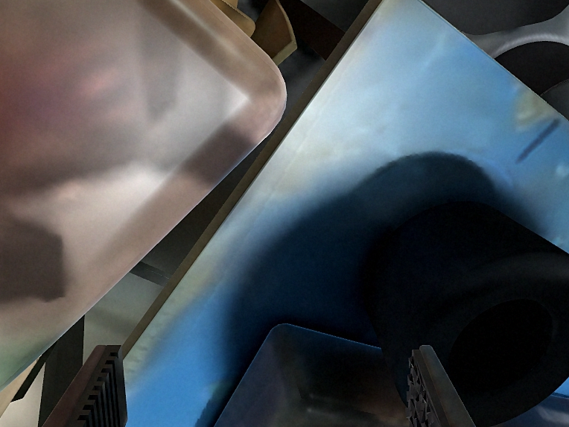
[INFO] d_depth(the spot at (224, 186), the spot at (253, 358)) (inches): 28.2
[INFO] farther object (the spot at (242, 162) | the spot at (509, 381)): spot at (242, 162)
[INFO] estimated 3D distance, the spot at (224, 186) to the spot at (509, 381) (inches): 31.6
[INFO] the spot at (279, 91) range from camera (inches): 8.4
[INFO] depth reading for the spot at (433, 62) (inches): 13.4
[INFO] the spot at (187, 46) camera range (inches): 7.6
